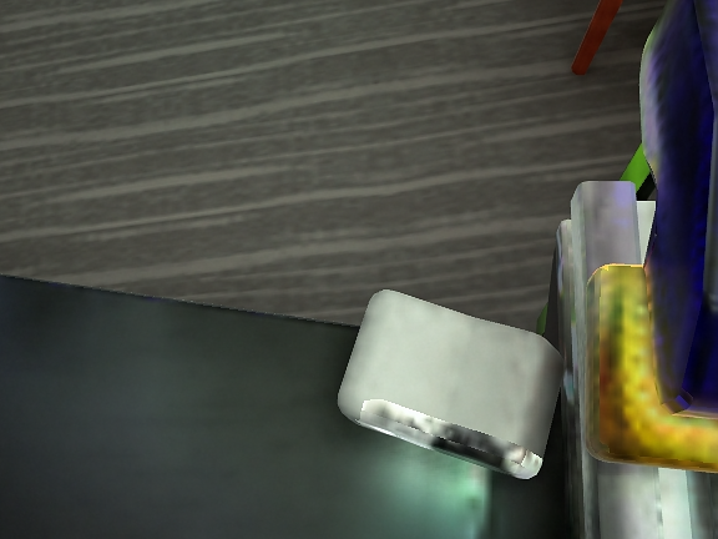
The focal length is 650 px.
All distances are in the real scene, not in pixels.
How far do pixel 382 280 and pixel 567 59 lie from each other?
1.610 feet

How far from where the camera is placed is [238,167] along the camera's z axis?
1.095 meters

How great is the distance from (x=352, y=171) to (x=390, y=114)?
0.406ft

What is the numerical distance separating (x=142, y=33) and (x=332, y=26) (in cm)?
37.0

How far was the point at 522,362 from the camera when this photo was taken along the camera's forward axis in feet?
0.455

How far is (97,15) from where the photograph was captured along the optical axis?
1.252 metres

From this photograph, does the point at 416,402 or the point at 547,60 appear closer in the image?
the point at 416,402

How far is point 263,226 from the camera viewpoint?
3.447 ft

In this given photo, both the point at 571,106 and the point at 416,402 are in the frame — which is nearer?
the point at 416,402

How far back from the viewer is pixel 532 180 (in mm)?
1029

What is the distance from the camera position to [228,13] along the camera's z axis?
47.88 inches

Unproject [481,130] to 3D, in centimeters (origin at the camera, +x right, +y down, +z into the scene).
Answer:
(20.0, -22.7, 106.9)

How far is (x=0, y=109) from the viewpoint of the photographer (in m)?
1.198

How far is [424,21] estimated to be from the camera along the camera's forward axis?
1.158 m

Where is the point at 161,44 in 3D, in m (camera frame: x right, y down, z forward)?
(-0.375, -0.427, 1.208)

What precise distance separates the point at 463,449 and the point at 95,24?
52.70 inches

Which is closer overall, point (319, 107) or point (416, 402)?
point (416, 402)
